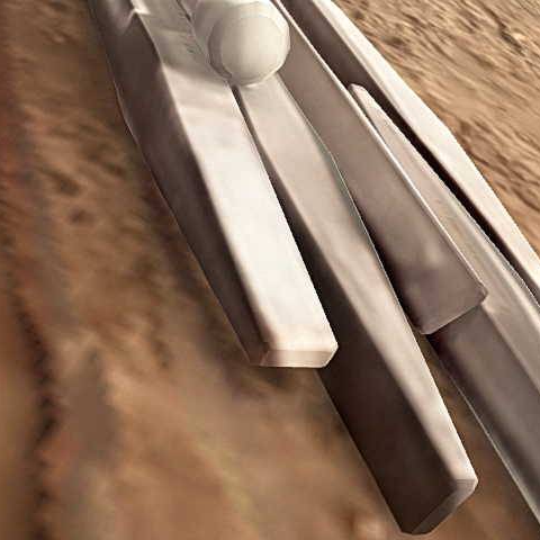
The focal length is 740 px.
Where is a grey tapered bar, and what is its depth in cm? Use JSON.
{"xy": [221, 173], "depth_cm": 14.3}
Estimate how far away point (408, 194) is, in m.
0.159
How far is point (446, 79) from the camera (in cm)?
32.0
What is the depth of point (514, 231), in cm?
18.5
